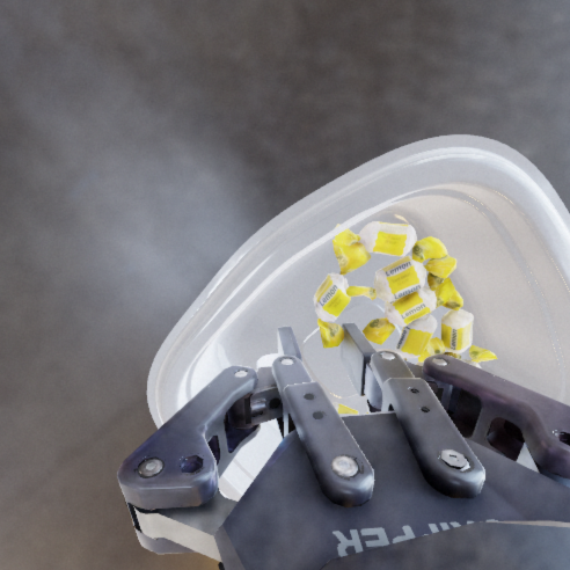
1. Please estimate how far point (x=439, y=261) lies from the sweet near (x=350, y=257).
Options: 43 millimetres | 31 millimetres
43 millimetres
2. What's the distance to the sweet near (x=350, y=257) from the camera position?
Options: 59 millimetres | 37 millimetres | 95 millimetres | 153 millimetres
153 millimetres
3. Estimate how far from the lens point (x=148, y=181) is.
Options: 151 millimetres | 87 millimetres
151 millimetres
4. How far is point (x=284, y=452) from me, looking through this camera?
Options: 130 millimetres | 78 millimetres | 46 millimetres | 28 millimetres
78 millimetres
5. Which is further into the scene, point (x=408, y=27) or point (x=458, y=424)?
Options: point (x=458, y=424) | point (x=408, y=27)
point (x=408, y=27)
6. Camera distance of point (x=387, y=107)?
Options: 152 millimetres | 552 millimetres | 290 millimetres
152 millimetres
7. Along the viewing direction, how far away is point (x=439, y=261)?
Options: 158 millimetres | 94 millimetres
158 millimetres
